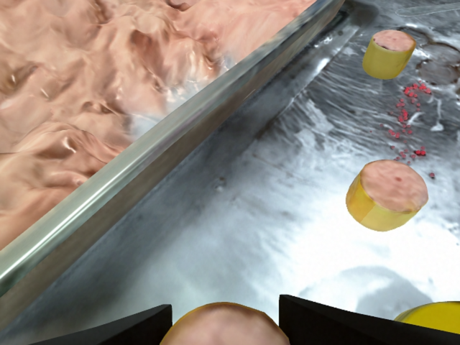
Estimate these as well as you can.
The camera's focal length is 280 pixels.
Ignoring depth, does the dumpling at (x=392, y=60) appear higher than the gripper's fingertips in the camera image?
Yes.
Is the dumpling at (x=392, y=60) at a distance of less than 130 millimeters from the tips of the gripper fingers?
No.
